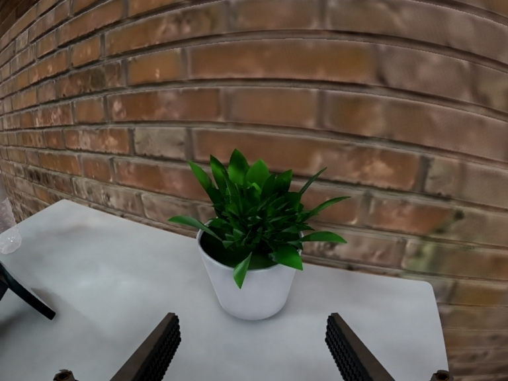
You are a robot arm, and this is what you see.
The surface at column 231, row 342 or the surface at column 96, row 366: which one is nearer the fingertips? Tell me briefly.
Looks like the surface at column 231, row 342.
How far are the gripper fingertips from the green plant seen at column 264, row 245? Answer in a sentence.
Distance is 9.9cm.
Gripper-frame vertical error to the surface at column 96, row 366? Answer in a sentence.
Move the gripper 9.5cm down.
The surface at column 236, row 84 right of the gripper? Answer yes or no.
no
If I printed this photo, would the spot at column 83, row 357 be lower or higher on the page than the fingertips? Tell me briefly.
In the photo, the spot at column 83, row 357 appears lower than the fingertips.
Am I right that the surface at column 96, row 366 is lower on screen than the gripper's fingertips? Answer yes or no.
Yes.
